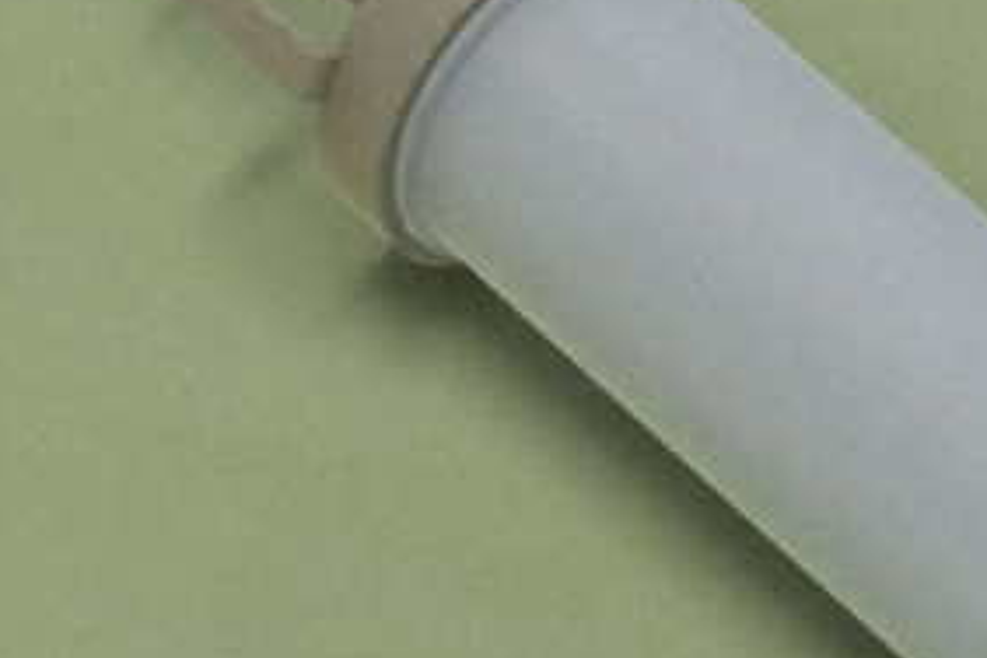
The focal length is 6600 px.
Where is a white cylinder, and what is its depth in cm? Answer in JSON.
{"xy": [628, 155], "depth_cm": 72.8}
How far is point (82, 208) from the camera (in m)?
0.787
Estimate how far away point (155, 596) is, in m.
0.744
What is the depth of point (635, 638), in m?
0.736
